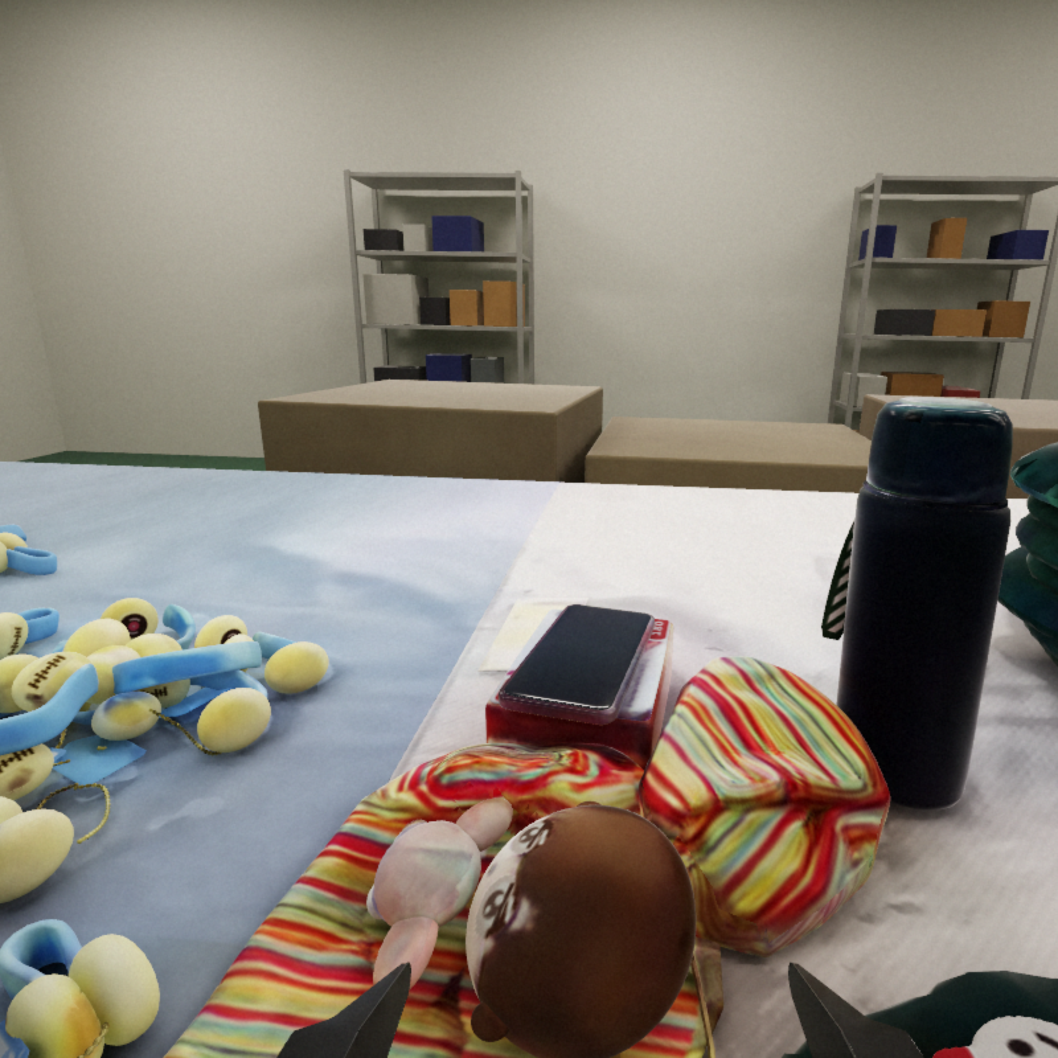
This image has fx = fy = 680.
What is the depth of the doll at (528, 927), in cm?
29.0
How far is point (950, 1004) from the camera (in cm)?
26.8
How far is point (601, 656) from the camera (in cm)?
47.1
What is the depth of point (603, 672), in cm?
44.8
